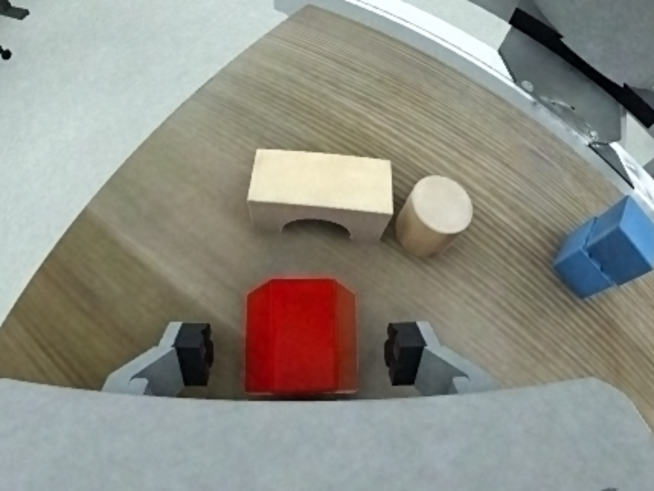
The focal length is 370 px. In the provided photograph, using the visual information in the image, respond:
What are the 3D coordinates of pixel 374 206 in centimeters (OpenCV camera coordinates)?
(2.0, -1.6, 15.4)

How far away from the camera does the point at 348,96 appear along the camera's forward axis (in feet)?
0.708

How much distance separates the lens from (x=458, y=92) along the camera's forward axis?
0.229 meters

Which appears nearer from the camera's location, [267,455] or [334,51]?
[267,455]

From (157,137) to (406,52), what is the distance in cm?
17.8

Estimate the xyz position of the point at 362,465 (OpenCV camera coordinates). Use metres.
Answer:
(0.008, 0.043, 0.065)

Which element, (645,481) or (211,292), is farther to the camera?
(211,292)

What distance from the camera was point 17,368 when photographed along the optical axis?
0.134m

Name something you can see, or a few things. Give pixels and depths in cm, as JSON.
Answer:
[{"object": "wooden bridge block", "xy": [308, 179], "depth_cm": 15.7}, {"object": "blue block", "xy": [590, 275], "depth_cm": 16.3}, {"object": "short wooden cylinder", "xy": [433, 220], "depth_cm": 15.2}, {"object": "red hexagonal block", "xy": [282, 360], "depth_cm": 11.6}]

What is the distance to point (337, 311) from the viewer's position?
125 millimetres

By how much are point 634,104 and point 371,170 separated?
1.021ft

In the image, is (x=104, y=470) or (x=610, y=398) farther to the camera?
(x=610, y=398)

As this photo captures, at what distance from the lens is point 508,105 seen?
0.231m

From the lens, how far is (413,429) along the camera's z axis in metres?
0.074

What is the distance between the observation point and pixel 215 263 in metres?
0.167

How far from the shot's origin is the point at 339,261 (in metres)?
0.172

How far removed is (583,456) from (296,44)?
26.6 cm

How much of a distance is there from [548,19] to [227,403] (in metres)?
0.396
